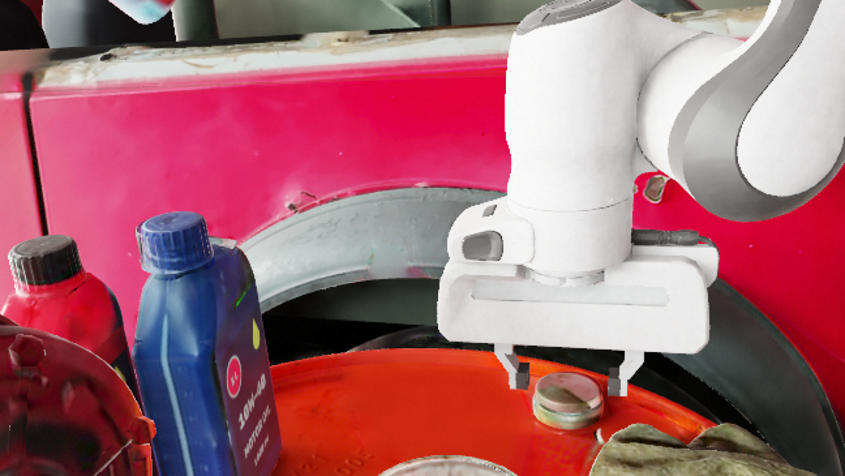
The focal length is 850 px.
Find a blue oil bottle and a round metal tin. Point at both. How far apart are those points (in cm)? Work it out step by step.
Blue oil bottle: at (236, 450), depth ≈ 58.7 cm
Round metal tin: at (583, 419), depth ≈ 67.7 cm
Offset across the image ≈ 26.7 cm
Depth offset = 67.7 − 58.7 = 9.0 cm
Total distance = √(offset across the image² + depth offset²) = √(26.7² + 9.0²) = 28.2 cm
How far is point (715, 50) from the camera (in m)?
0.525
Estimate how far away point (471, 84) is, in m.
0.814
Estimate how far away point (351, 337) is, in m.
1.464
